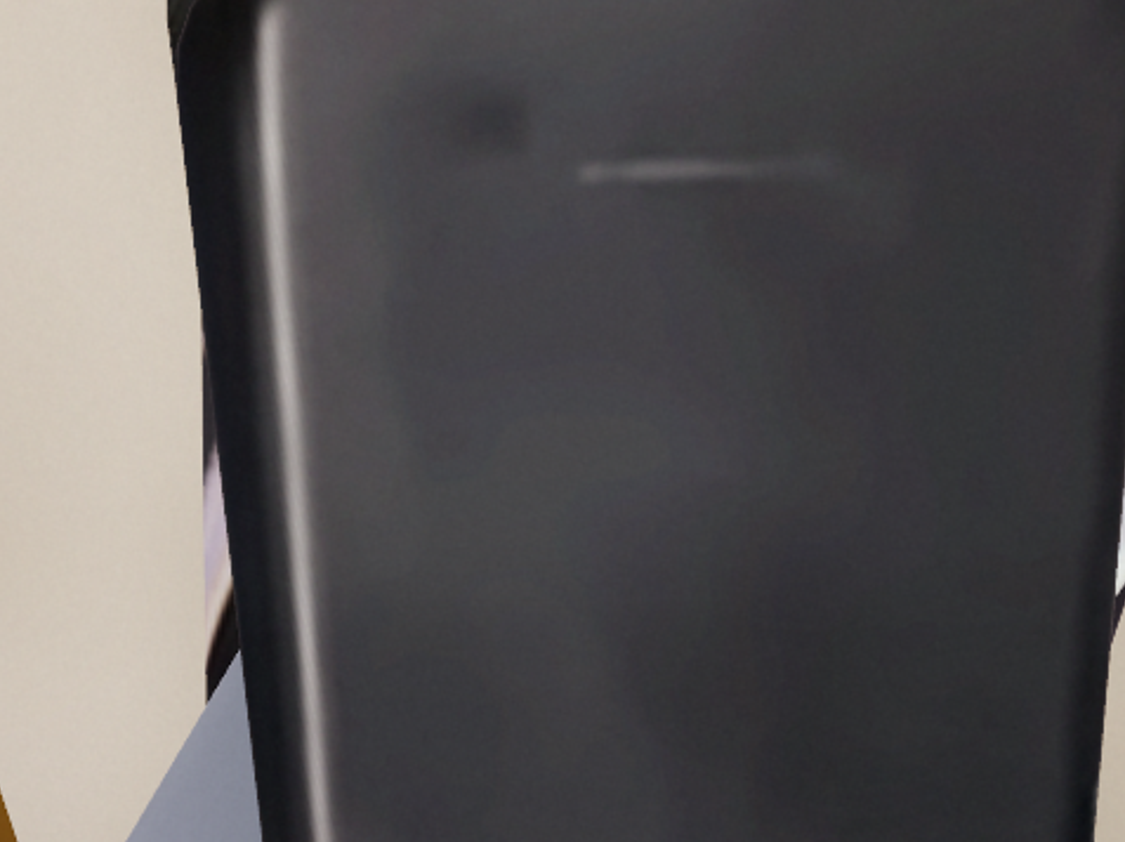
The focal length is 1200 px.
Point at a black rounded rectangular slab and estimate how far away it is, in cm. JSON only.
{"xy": [612, 321], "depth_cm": 9.0}
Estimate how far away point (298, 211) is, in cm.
8.8
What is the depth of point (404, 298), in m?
0.090
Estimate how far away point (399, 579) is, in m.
0.095
